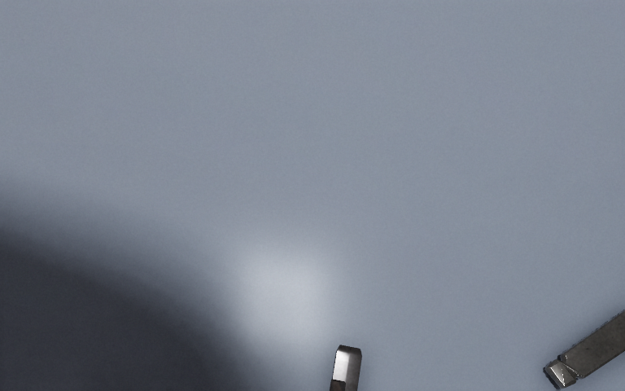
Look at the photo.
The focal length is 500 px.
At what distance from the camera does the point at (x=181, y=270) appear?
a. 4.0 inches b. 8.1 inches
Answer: a
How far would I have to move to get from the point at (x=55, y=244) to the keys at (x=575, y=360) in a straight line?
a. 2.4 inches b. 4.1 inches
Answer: b
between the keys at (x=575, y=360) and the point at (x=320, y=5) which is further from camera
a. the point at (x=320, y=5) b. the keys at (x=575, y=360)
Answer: a
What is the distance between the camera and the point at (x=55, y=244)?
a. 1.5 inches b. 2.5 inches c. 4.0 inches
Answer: c
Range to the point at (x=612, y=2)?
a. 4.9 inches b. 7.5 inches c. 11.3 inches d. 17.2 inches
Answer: a
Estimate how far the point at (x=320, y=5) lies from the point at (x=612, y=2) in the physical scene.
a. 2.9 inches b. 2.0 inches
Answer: a
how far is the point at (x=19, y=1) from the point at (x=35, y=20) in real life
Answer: 0.3 inches.
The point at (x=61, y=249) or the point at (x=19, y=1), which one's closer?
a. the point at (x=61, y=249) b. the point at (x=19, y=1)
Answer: a
